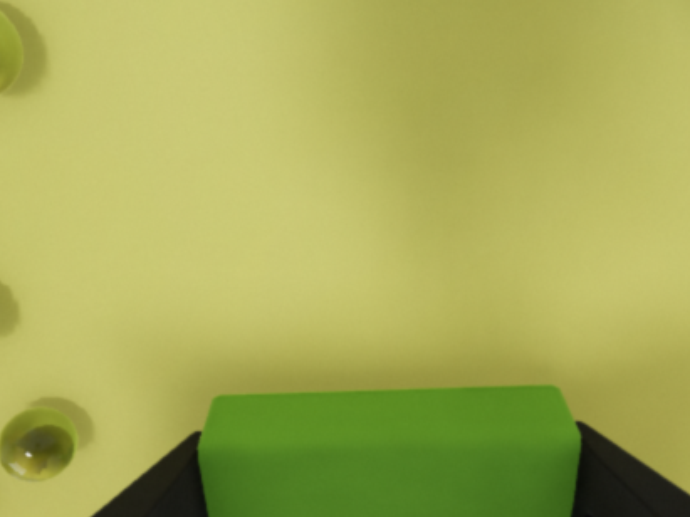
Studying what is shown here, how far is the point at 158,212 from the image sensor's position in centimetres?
11.0

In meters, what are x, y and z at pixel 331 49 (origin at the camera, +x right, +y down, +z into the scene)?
(-0.002, -0.030, 0.098)

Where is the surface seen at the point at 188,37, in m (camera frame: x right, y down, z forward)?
(-0.022, -0.031, 0.098)

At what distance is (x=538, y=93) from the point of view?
0.100 meters

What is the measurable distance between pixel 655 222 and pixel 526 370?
3.4 centimetres

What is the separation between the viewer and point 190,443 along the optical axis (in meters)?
0.104

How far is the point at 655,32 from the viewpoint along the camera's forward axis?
0.315ft

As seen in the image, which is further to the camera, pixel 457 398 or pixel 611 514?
pixel 457 398

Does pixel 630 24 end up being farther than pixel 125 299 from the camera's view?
No

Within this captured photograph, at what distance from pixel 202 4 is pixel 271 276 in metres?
0.043

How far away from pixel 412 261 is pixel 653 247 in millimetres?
39

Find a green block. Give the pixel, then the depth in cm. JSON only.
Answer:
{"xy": [442, 462], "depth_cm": 10.1}

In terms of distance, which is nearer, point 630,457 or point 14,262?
point 630,457

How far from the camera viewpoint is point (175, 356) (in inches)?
4.80

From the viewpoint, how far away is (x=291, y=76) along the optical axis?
10.0 centimetres

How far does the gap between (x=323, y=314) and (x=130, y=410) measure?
4.2 cm

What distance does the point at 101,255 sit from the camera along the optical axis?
0.114m

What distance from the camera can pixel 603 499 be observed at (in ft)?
0.298
